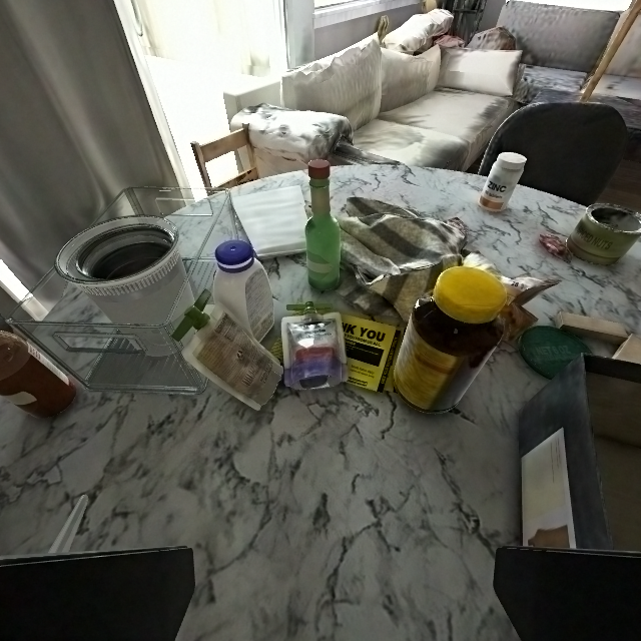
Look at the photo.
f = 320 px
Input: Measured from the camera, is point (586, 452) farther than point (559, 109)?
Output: Nope.
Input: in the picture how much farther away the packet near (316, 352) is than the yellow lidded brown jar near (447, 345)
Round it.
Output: Roughly 11 cm.
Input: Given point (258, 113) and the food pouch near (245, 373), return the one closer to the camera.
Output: The food pouch near (245, 373).
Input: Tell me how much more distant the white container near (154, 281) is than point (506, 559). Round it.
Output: Roughly 25 cm.
